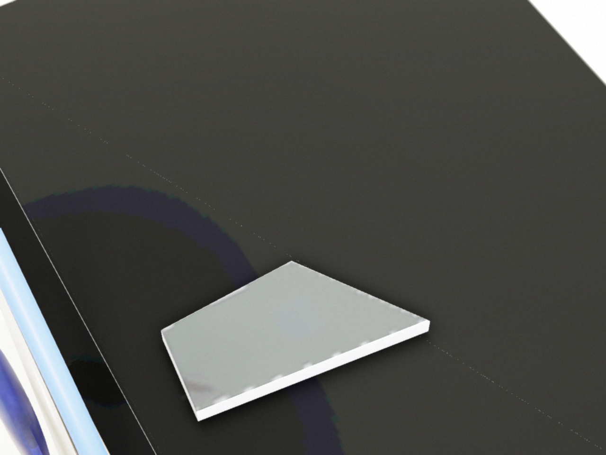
The flat trapezoidal slab at (214, 356) is how far from the camera? Use m. Answer in JSON.
Answer: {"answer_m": 0.367}
Please tell me the depth of the point at (279, 301) as seen from the camera. Use m. Answer in JSON.
Answer: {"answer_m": 0.377}
Guess how far the point at (349, 287) is from the lens. Use m. Answer in JSON.
Answer: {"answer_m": 0.380}
What's the distance from my viewpoint to the point at (366, 317)? Use m. Answer in JSON.
Answer: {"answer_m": 0.374}
What is the Euclidean distance between the point at (387, 335) and the point at (366, 317)? Use m. Answer in JSON.
Answer: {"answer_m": 0.008}
How far is it from the flat trapezoidal slab at (214, 356) over to the point at (279, 301)? Use m. Answer in JSON.
Answer: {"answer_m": 0.026}
How much distance separates the camera from the point at (329, 352)? Use m. Answer in JSON.
Answer: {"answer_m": 0.368}
